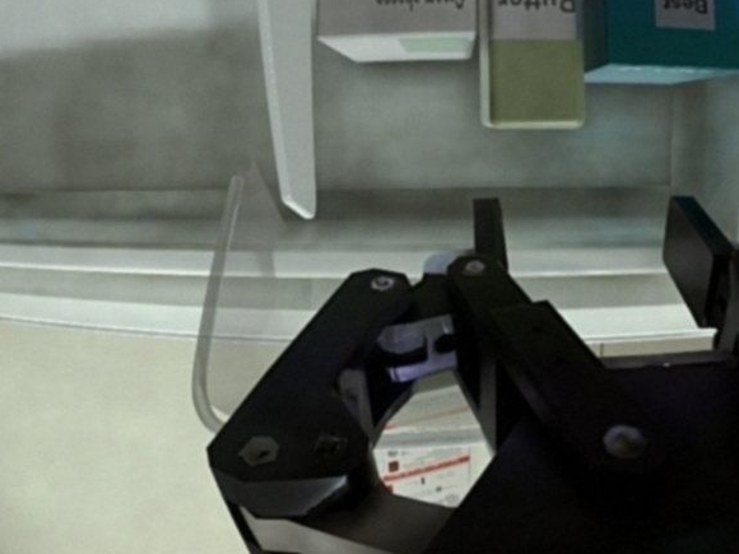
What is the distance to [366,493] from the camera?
0.082 metres

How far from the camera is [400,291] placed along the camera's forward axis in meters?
0.115

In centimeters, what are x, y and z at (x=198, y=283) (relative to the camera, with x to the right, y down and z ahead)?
(-9.3, 0.5, 31.6)

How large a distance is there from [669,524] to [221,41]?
300 mm

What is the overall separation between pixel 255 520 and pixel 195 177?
0.261 m

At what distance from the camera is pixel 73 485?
623 millimetres

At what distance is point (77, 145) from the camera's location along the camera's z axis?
0.321 meters

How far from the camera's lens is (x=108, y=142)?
31.7 centimetres

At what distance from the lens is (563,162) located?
11.19 inches

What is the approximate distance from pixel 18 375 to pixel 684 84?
66.7 cm

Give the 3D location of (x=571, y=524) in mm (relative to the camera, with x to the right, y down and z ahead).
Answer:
(24, 32, 68)

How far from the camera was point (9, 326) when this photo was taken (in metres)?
0.564

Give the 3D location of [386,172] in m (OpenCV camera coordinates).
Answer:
(0.008, -0.053, 0.299)

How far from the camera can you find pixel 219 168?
12.24 inches

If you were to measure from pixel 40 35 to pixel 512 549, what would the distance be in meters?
0.370

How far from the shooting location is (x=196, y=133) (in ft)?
1.010
